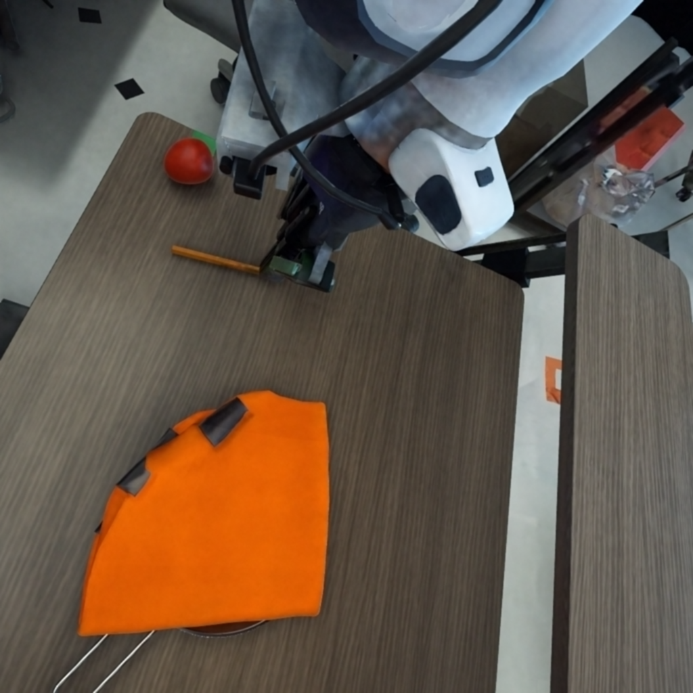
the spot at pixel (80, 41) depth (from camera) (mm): 1207
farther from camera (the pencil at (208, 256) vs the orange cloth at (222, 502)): pencil
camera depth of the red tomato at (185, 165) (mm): 408
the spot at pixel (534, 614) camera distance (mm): 1232
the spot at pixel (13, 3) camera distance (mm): 1168
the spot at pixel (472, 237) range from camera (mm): 268
